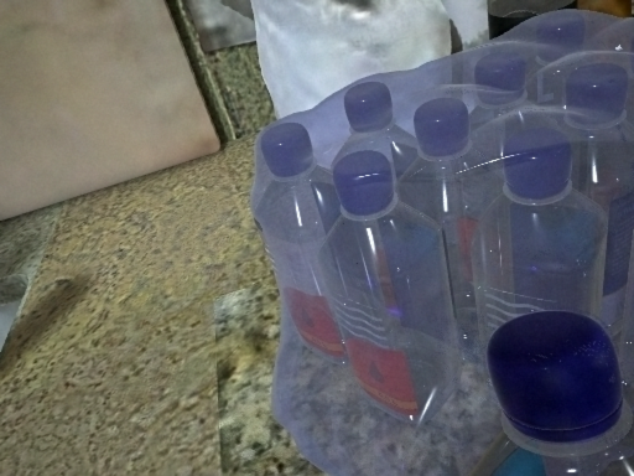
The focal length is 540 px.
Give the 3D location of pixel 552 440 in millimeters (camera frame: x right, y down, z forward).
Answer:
(57, 49, 132)

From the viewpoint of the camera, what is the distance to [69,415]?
440 millimetres

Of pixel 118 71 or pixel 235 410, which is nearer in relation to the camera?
pixel 235 410

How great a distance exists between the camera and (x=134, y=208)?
698mm

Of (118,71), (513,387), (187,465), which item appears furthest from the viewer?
(118,71)

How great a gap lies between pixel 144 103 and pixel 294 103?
232 millimetres

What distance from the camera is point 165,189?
72.1cm

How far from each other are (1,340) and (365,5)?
0.606m

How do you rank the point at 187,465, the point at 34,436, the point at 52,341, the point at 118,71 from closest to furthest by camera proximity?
the point at 187,465
the point at 34,436
the point at 52,341
the point at 118,71

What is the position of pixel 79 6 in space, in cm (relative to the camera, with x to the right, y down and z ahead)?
(-27.8, -27.1, 63.8)

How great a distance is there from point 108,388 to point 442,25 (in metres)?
0.460

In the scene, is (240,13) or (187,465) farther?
(240,13)

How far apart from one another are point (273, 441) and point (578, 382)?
0.935 feet

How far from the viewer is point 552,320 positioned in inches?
5.58

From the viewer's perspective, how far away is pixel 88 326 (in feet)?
1.730

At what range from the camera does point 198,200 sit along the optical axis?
2.210ft

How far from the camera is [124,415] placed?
1.397 ft

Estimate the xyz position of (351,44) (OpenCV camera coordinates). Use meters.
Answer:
(0.034, -0.196, 0.549)

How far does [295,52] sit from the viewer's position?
57.2 centimetres

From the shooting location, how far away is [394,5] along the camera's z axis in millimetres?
536

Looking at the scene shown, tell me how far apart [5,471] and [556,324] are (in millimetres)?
431

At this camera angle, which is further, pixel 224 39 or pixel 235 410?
pixel 224 39

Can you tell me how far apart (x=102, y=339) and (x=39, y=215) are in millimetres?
335
